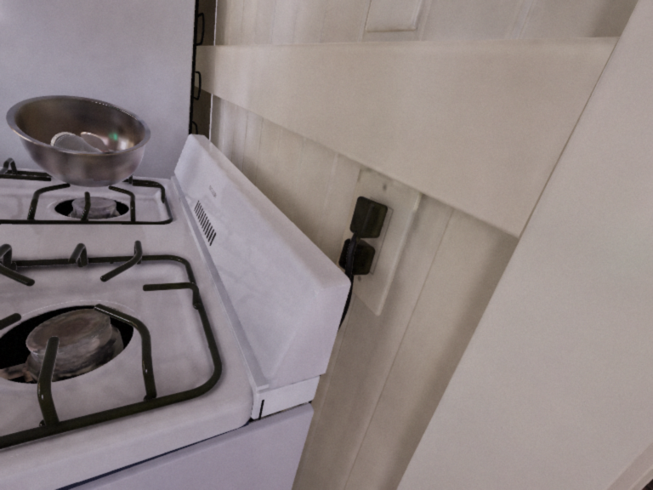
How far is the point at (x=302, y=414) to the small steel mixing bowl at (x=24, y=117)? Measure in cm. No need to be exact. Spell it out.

fifty-eight centimetres

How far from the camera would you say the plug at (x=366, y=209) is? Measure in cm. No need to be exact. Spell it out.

twenty-eight centimetres

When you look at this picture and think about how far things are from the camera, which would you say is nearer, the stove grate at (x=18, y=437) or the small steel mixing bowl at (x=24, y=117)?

the stove grate

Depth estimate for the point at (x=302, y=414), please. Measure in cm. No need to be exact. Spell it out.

twenty-nine centimetres

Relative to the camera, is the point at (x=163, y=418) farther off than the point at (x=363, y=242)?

no

